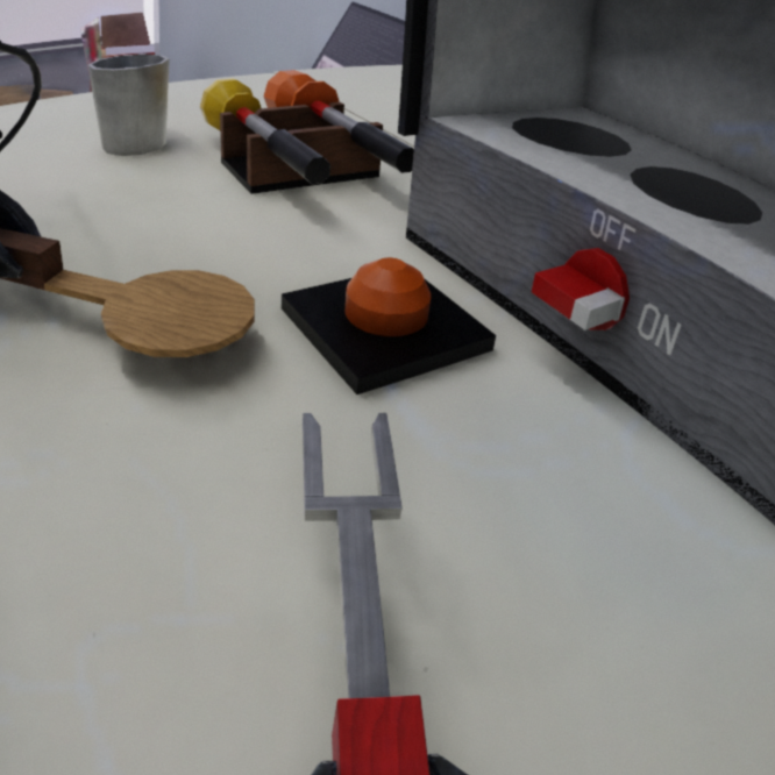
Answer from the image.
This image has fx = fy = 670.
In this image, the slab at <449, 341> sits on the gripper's right.
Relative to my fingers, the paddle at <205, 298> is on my left.
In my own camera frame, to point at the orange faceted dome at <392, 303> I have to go up.
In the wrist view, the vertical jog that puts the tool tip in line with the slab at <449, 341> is 4.3 cm up.
